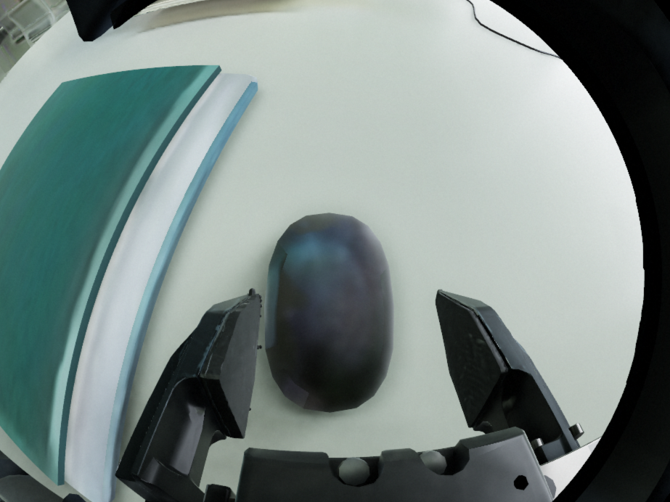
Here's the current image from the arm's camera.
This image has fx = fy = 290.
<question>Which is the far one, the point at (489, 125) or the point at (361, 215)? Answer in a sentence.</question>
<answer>Ranking the point at (489, 125) and the point at (361, 215) by depth, the farther comes out as the point at (489, 125).</answer>
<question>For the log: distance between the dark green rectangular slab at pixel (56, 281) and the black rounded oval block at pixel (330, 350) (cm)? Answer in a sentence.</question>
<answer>The dark green rectangular slab at pixel (56, 281) and the black rounded oval block at pixel (330, 350) are 17.9 cm apart.</answer>
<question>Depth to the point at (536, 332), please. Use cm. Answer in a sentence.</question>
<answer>In camera coordinates, the point at (536, 332) has a depth of 15.5 cm.</answer>
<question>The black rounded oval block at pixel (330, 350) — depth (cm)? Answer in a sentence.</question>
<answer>In camera coordinates, the black rounded oval block at pixel (330, 350) has a depth of 11.1 cm.</answer>
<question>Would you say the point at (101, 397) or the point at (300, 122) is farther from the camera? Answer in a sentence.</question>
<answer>Of the point at (101, 397) and the point at (300, 122), the one sitting further away is the point at (300, 122).</answer>
